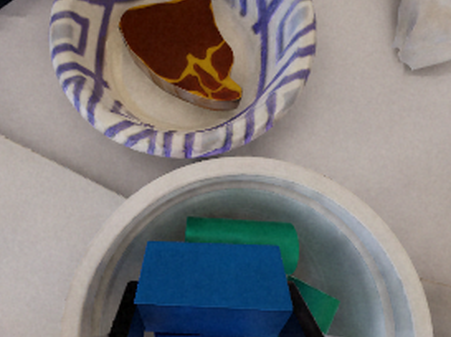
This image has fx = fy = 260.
What would the long blue block at 202,306 measure tip to tip? Round it. Tell me briefly.
Roughly 2in at its longest.
What would you say the width of the brown toy steak is? Round it. Tell me briefly.
2in, roughly.
Quick one: is the long blue block at 202,306 under 3in wide?
Yes.
hey which is further back, the patterned dish at 81,17 or the long blue block at 202,306
Answer in a sentence.
My answer is the patterned dish.
I want to know how far the patterned dish at 81,17 is from the brown toy steak at 166,38. Round it. Answer in a sentence.
It comes to 2in.
